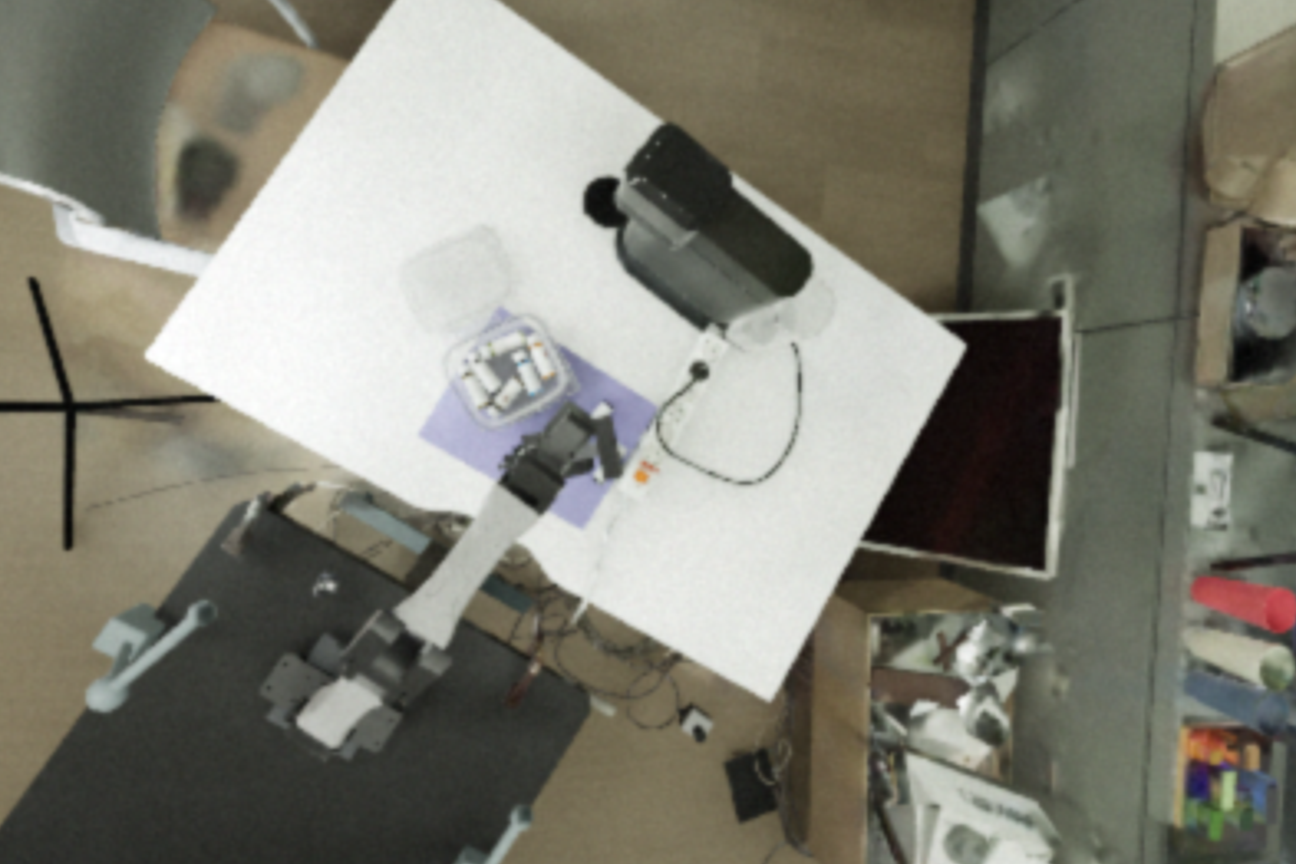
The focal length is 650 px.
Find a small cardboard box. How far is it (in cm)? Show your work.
Position in the image: (1274, 344)
Edges: (1250, 224), (1259, 424)
Size in the image = √((1259 − 1250)² + (424 − 224)²) = 200 px
Physical size ≈ 39.9 cm
Depth = focal length × physical size / size in the image = 650 × 39.9 / 200 = 129.7 cm
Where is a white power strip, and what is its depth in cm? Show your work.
Position in the image: (634, 483)
Edges: (620, 510), (716, 336)
Size in the image = √((716 − 620)² + (510 − 336)²) = 199 px
Physical size ≈ 35.3 cm
Depth = focal length × physical size / size in the image = 650 × 35.3 / 199 = 115.3 cm
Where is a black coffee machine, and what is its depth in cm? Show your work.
Position in the image: (713, 272)
Edges: (625, 168), (764, 308)
Size in the image = √((764 − 625)² + (308 − 168)²) = 197 px
Physical size ≈ 28.4 cm
Depth = focal length × physical size / size in the image = 650 × 28.4 / 197 = 93.7 cm
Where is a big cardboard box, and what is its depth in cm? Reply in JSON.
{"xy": [901, 779], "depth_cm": 161.3}
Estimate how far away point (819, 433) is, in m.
1.249
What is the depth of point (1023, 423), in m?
1.709
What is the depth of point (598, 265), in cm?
115.3
